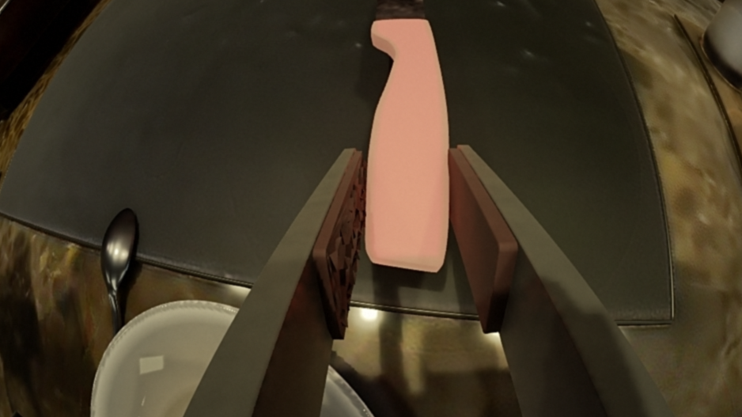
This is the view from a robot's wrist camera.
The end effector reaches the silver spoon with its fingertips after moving 148 mm left, 29 mm down and 19 mm forward.
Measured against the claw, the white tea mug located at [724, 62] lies right.
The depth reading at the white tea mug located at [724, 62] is 161 mm.
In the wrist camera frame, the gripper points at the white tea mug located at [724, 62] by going up.
